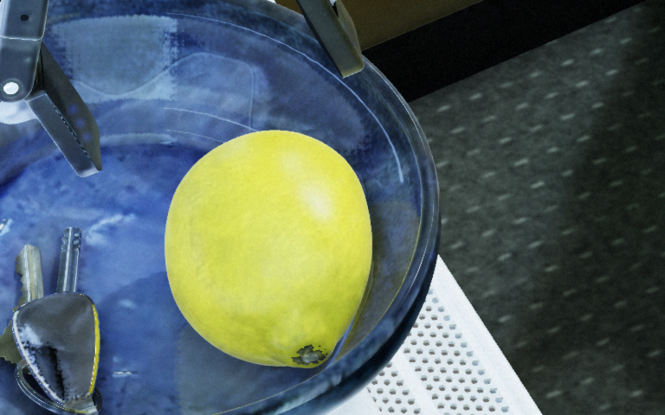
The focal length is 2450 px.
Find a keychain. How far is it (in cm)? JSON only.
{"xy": [63, 349], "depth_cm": 75.3}
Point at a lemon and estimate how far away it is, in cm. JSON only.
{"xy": [288, 217], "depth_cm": 71.9}
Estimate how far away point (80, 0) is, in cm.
79.5
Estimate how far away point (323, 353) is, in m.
0.729
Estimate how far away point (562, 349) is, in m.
1.725
